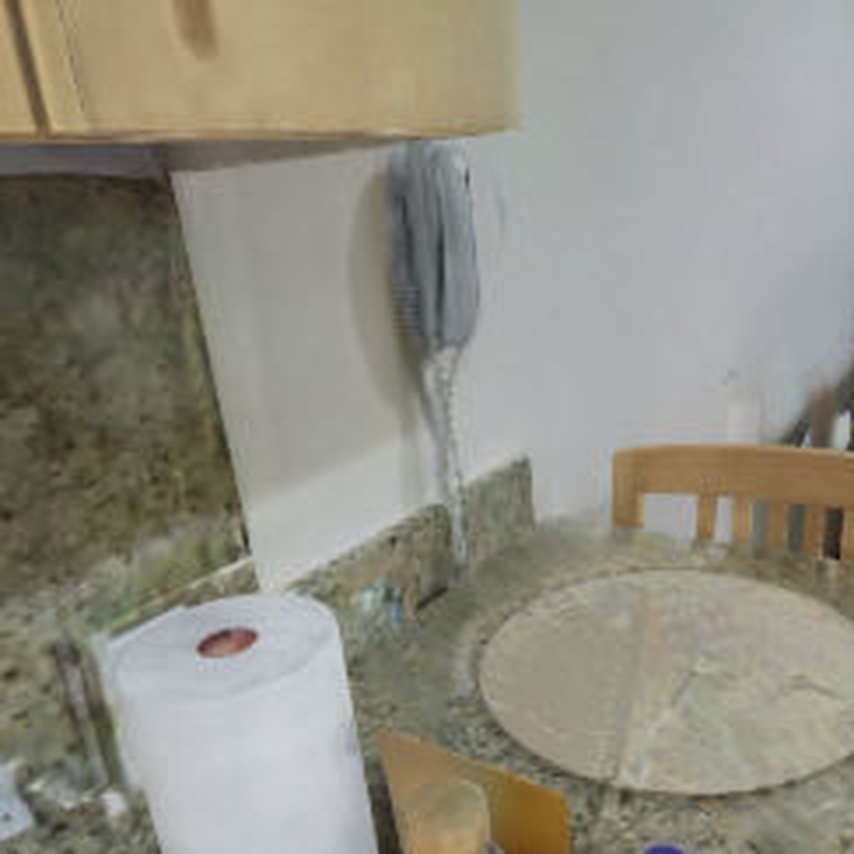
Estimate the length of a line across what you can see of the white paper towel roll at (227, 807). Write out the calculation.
Real size ≈ 13.9 cm
Endpoints: (154, 821), (363, 783)
Size in the image = sqrt((363 - 154)^2 + (821 - 783)^2) = 212 px
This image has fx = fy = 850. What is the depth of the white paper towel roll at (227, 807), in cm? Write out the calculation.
Depth = focal length * real size / size in the image = 850 * 13.9 / 212 = 55.7 cm
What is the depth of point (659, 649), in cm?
81.9
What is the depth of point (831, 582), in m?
0.93
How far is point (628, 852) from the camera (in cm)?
58.9
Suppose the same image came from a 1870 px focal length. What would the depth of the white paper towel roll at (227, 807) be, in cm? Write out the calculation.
Depth = focal length * real size / size in the image = 1870 * 13.9 / 212 = 122.6 cm
